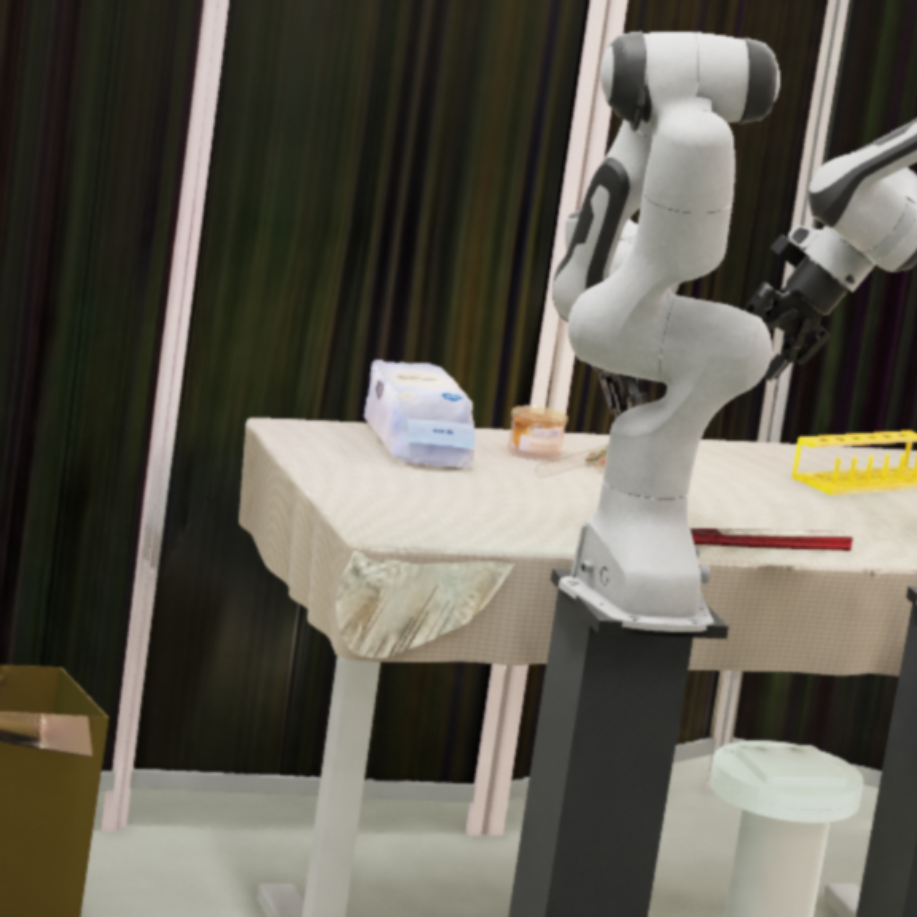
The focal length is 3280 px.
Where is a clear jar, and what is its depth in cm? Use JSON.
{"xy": [545, 446], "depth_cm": 477.3}
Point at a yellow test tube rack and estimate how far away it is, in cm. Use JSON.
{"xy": [871, 476], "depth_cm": 494.8}
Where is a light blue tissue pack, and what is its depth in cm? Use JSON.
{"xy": [438, 437], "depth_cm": 463.1}
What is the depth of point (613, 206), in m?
4.182
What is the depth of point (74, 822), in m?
4.711
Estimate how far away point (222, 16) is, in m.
4.825
